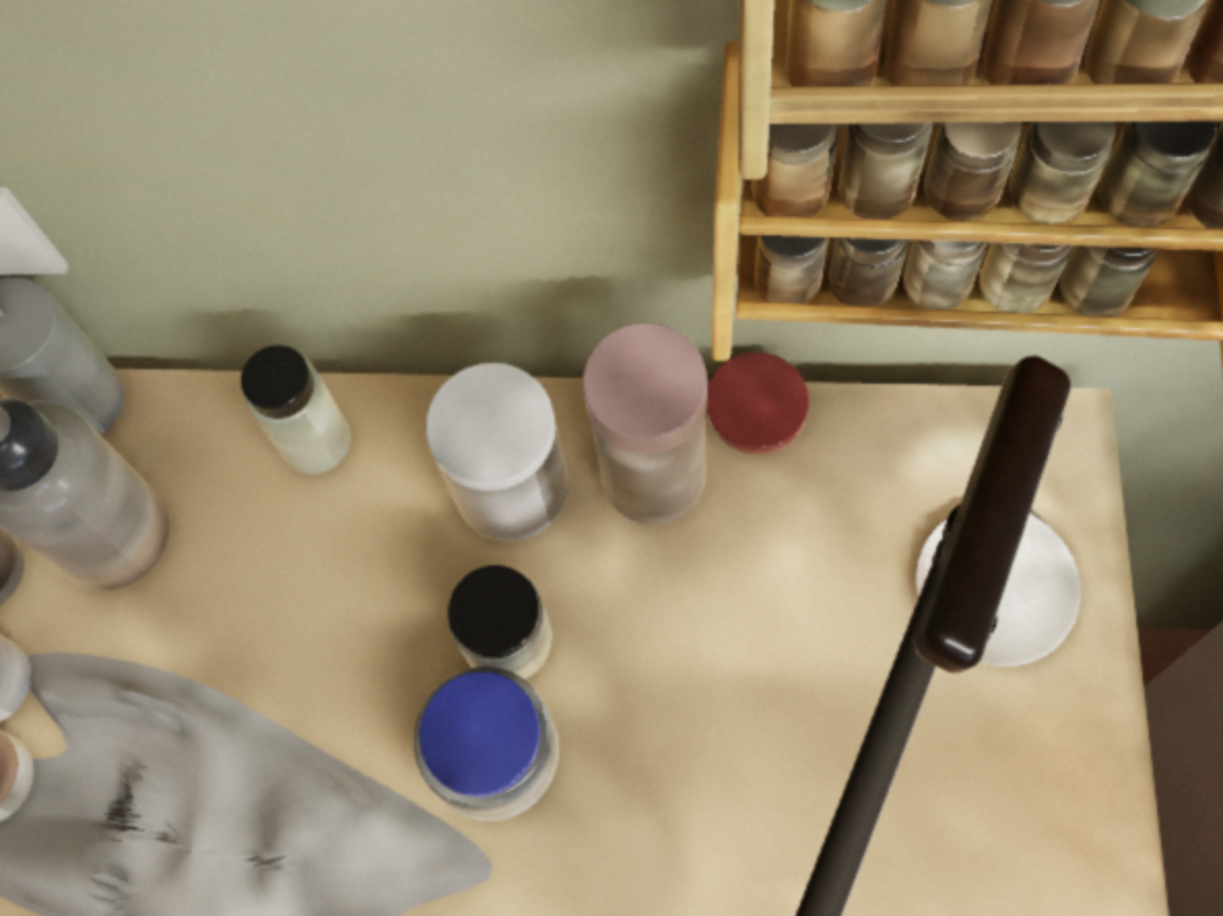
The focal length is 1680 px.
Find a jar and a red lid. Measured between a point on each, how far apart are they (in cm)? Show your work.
Jar: pixel (500, 461), depth ≈ 108.2 cm
Red lid: pixel (766, 405), depth ≈ 121.8 cm
Offset across the image ≈ 18.4 cm
Depth offset = 121.8 - 108.2 = 13.6 cm
Total distance = √(offset across the image² + depth offset²) = √(18.4² + 13.6²) = 22.9 cm
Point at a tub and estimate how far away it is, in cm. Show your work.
Position in the image: (489, 712)
Opposite edges: (433, 689), (540, 796)
Apparent size = √((540 - 433)² + (796 - 689)²) = 151 px
Actual size ≈ 10.0 cm
Depth = focal length · actual size / apparent size = 1680 · 10.0 / 151 = 111.3 cm
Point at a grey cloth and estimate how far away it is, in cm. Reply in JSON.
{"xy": [203, 772], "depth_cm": 112.4}
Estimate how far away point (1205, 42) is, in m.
0.753
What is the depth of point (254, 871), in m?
1.102
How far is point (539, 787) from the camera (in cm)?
109.1
